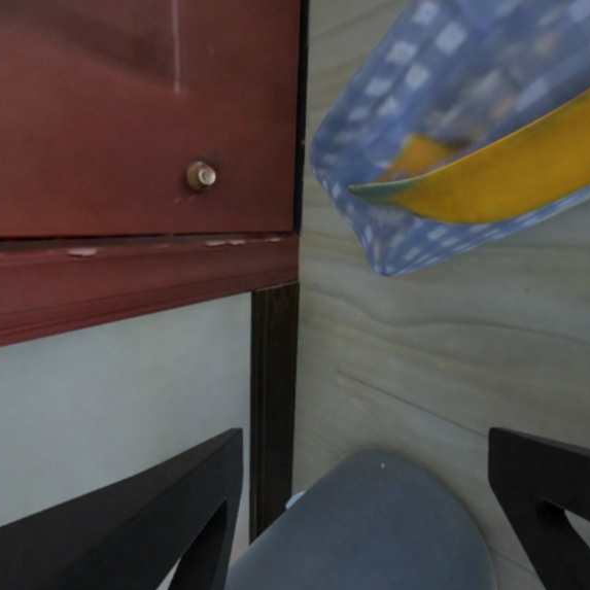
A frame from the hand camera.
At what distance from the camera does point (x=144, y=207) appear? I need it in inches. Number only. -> 11.3
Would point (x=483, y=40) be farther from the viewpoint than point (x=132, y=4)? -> no
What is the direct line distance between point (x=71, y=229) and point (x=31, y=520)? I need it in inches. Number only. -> 11.3
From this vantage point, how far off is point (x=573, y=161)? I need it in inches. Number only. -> 3.9
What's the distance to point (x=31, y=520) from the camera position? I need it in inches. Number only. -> 1.2
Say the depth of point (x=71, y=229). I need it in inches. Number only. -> 9.9
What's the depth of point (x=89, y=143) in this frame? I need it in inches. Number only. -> 9.5
